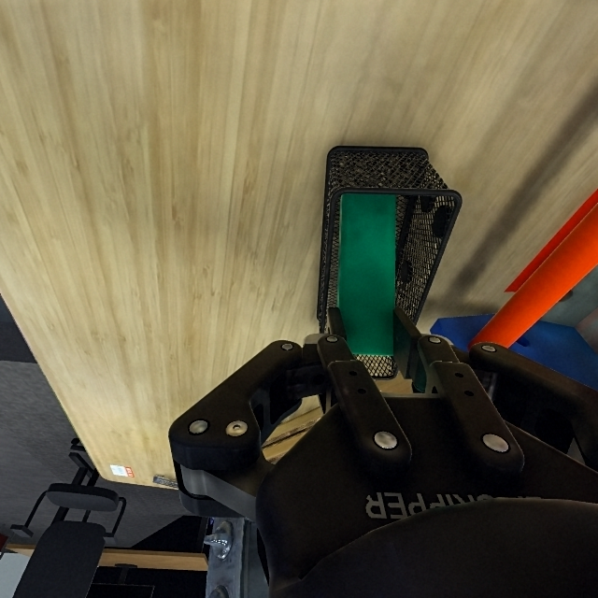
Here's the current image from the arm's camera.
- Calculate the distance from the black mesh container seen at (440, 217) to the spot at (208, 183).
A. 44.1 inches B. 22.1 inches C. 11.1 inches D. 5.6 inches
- D
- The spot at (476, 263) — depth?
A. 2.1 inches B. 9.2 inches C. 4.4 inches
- B
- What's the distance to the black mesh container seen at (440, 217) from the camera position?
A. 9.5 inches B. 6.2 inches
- B
